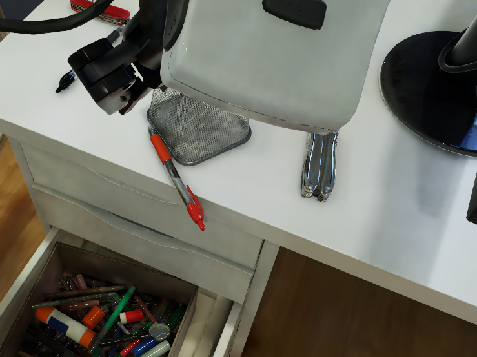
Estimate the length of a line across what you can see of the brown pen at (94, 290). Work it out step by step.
True size ≈ 12.2 cm
Edges: (43, 296), (123, 287)
Size in the image = √((123 - 43)² + (296 - 287)²) = 81 px
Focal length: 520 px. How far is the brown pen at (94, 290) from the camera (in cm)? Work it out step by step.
Distance from the camera = focal length × true size / size in the image = 520 × 12.2 / 81 = 78.3 cm
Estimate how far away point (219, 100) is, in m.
0.162
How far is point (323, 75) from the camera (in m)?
0.163
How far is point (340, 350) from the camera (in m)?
1.170
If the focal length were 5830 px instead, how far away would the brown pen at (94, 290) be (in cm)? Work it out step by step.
Distance from the camera = focal length × true size / size in the image = 5830 × 12.2 / 81 = 878.1 cm
